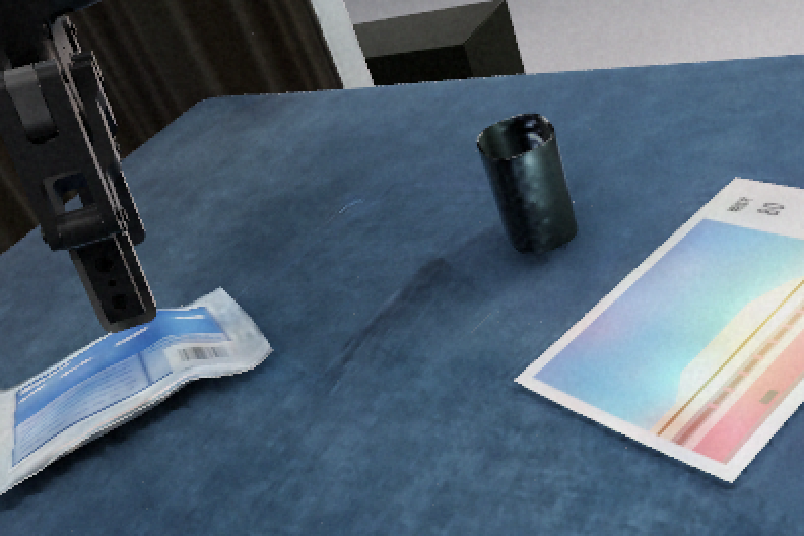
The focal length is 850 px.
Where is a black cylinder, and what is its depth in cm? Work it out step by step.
Pixel: (522, 147)
Edges: (509, 118), (551, 249)
Size in pixels = √((551 − 509)² + (249 − 118)²) = 138 px
Real size ≈ 6.1 cm
Depth = focal length × real size / size in pixels = 850 × 6.1 / 138 = 37.6 cm
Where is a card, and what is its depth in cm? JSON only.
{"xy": [786, 269], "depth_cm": 31.3}
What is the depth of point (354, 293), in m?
0.402
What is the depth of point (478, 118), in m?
0.501
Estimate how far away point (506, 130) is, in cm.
37.5
